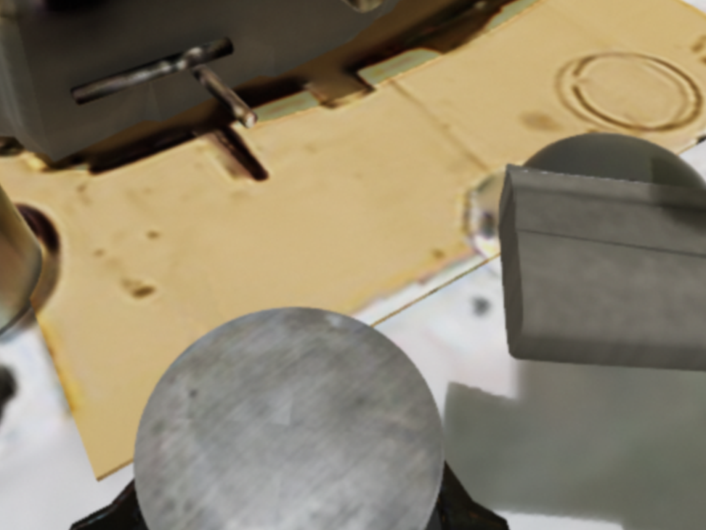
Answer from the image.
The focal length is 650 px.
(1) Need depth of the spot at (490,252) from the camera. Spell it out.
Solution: Two hundred fifty-three millimetres.
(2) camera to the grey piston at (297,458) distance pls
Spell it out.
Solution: One hundred eight millimetres.
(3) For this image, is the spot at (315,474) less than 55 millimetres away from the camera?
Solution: Nope.
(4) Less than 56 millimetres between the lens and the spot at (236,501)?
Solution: Nope.
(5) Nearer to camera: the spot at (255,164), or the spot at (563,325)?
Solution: The spot at (563,325).
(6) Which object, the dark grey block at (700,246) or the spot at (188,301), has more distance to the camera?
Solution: The spot at (188,301).
